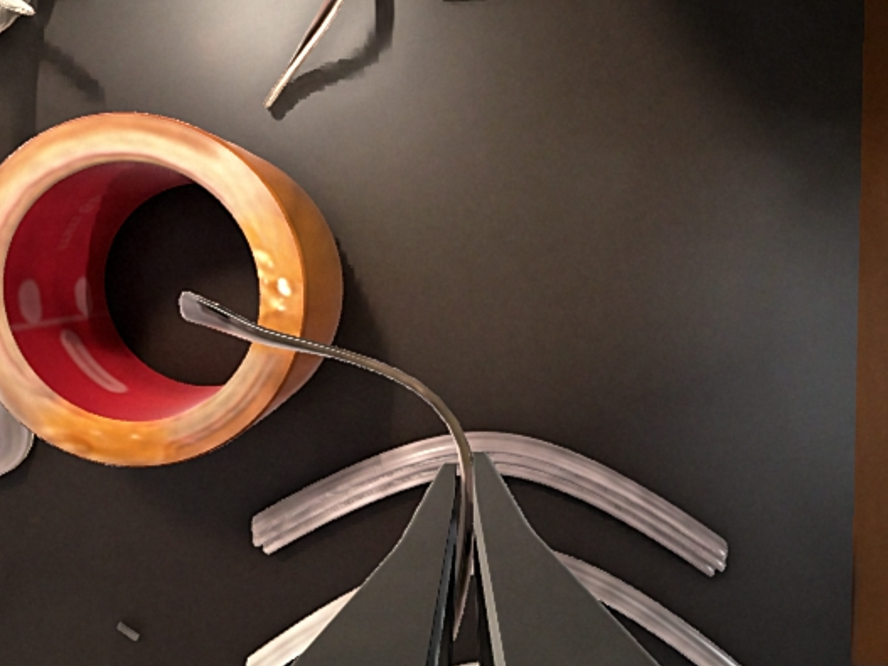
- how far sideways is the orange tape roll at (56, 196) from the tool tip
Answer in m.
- Left: 0.121 m
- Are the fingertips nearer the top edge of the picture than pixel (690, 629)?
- Yes
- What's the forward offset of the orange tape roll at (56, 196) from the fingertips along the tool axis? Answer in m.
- About 0.055 m
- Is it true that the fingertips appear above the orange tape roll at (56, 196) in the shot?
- No
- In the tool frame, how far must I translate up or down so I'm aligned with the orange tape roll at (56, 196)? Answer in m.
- Up: 0.053 m
